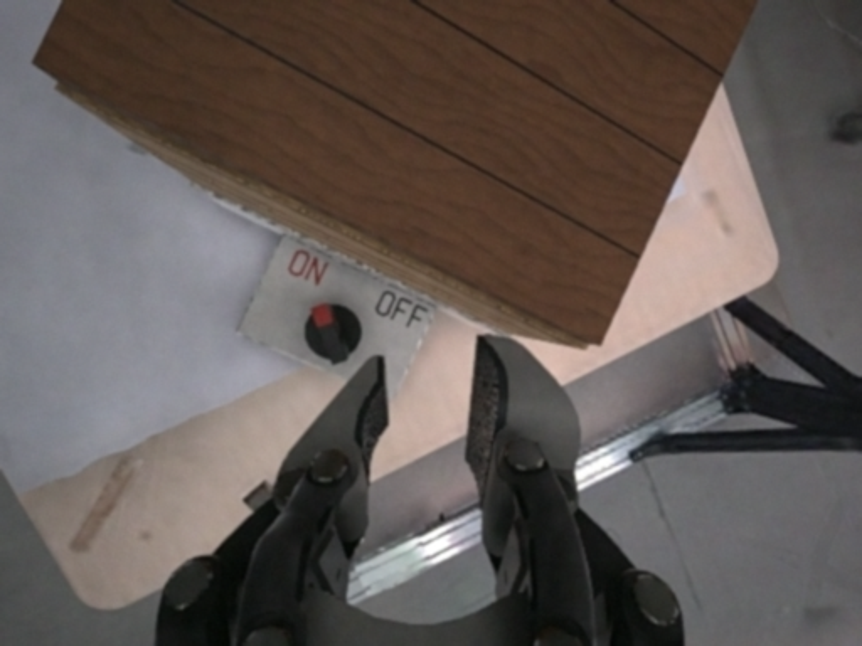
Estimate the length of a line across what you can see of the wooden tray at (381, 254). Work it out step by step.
Physical span ≈ 18.7 cm
Opposite edges: (72, 102), (567, 346)
Span in the image = √((567 - 72)² + (346 - 102)²) = 552 px
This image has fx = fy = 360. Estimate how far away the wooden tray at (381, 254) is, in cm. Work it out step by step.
Distance = focal length × physical span / span in the image = 360 × 18.7 / 552 = 12.2 cm
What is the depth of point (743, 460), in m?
1.052
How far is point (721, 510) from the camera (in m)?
1.049
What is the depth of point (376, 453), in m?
0.271
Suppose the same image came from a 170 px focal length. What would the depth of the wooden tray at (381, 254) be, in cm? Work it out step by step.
Distance = focal length × physical span / span in the image = 170 × 18.7 / 552 = 5.8 cm
